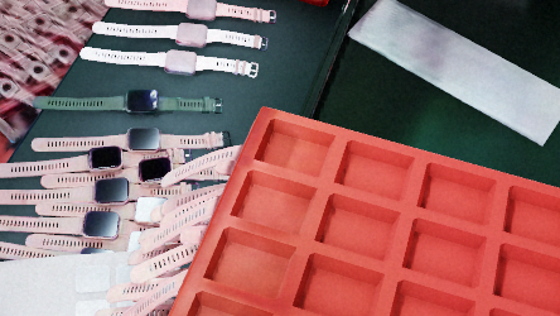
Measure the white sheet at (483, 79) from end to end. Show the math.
True span ≈ 31.2 cm
Edge pixels: (365, 12), (558, 122)
Apparent span = sqrt((558 - 365)^2 + (122 - 12)^2) = 222 px
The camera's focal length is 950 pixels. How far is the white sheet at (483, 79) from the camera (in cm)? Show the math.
Depth = focal length * true span / apparent span = 950 * 31.2 / 222 = 133.5 cm
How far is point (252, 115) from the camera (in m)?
1.271
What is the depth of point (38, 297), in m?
1.069
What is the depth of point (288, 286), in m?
0.792
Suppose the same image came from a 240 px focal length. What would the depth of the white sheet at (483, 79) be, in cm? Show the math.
Depth = focal length * true span / apparent span = 240 * 31.2 / 222 = 33.7 cm
